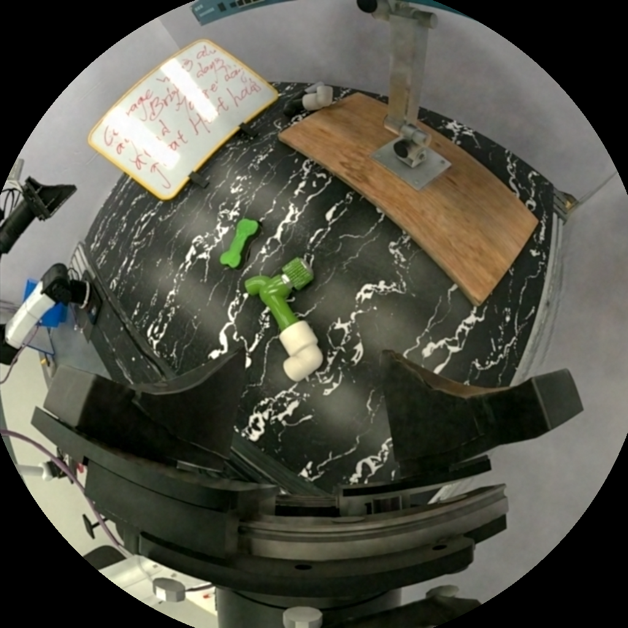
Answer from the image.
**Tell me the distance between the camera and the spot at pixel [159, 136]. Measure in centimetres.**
28.4 cm

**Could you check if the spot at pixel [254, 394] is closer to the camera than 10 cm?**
no

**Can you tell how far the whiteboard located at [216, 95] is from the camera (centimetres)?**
29.4 cm

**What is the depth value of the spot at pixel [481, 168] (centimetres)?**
26.2 cm

